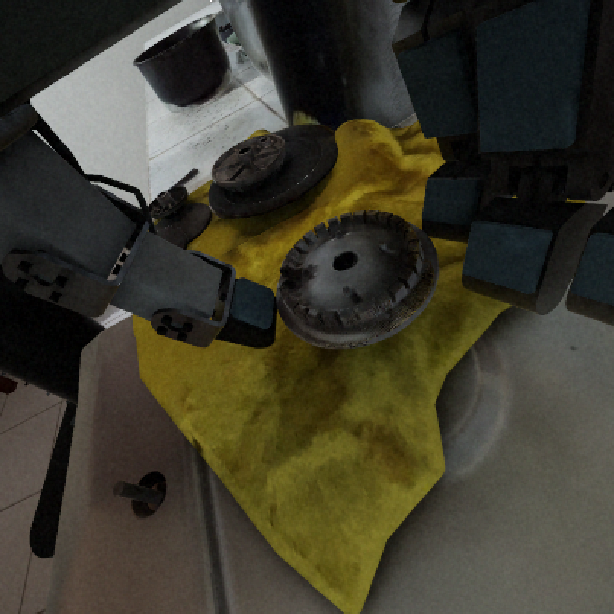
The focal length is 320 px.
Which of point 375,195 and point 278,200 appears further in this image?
point 278,200

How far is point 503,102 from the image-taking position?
84mm

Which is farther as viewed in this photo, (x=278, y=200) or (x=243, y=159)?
(x=243, y=159)

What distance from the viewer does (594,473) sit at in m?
0.120

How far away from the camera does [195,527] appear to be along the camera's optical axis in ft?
0.459

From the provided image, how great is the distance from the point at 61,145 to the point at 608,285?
16.2 cm

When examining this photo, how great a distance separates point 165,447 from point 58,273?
0.115 m

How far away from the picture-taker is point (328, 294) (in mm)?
129

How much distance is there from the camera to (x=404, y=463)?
0.123 m

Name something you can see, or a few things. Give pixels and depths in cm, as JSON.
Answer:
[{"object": "stove knob stem", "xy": [143, 492], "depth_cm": 14.9}, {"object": "black pot", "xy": [191, 72], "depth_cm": 53.4}, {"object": "large black burner cap", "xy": [303, 157], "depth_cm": 28.3}]

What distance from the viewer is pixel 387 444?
127 millimetres

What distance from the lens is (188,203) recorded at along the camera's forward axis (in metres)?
0.348

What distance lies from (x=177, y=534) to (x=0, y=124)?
166mm

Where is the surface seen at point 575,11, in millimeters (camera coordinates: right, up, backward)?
(51, 57, -65)

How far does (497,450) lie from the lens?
13.2 centimetres

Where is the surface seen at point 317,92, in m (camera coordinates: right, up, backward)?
(0.008, 0.193, -0.284)

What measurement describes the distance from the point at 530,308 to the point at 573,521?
0.078 metres
